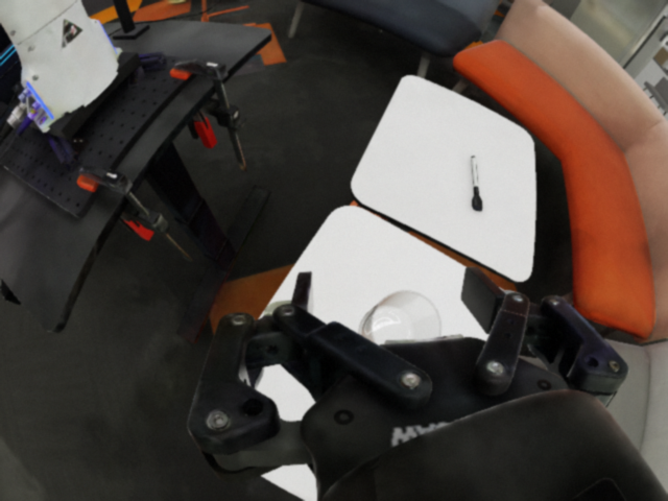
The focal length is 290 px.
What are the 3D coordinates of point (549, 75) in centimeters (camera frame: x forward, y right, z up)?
(108.9, 116.3, 94.3)

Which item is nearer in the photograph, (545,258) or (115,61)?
(115,61)

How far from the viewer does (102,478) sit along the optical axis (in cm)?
64.8

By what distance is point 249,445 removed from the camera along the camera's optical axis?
0.062 metres

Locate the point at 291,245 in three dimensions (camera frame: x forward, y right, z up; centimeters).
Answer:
(108.2, -15.6, 1.7)

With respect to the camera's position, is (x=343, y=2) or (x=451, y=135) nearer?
(x=451, y=135)

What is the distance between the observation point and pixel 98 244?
27.3 cm

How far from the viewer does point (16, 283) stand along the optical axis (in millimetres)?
229

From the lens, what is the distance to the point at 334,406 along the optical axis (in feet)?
0.231

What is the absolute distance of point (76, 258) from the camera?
0.841 feet

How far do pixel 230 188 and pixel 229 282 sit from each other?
39.6 centimetres

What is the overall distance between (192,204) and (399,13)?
1.335m

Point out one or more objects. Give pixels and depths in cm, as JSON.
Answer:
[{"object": "table", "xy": [433, 154], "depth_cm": 50.3}]

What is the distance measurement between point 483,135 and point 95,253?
2.342 feet

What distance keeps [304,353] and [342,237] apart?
0.316 meters

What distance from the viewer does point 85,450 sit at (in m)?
0.676

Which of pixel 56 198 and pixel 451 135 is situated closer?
pixel 56 198

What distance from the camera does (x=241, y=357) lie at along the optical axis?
87mm
